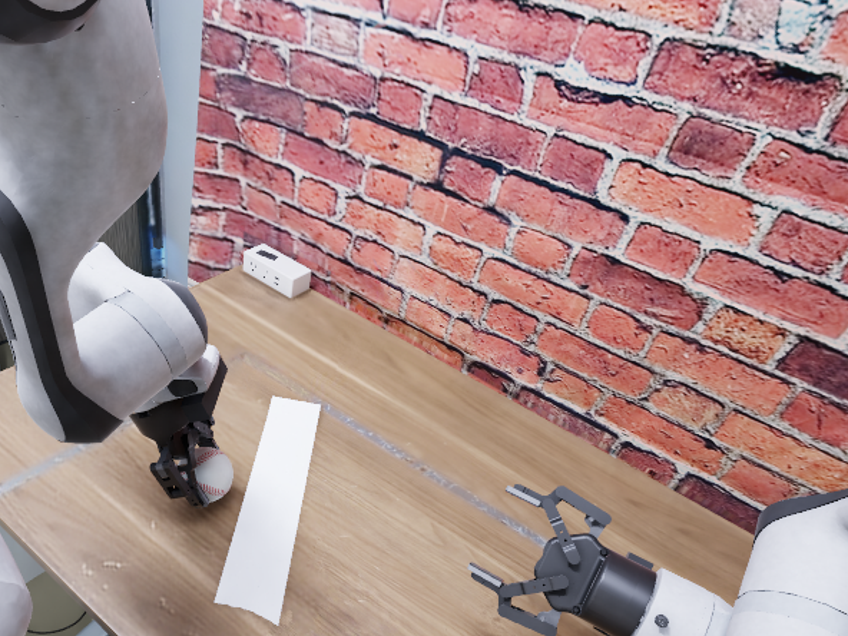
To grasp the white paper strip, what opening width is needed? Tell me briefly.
Close to 0.080 m.
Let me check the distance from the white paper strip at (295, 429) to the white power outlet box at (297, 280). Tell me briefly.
Around 0.385 m, point to point.
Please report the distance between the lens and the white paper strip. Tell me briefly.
Approximately 0.948 m.
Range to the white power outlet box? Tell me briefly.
I'd say 1.207 m.
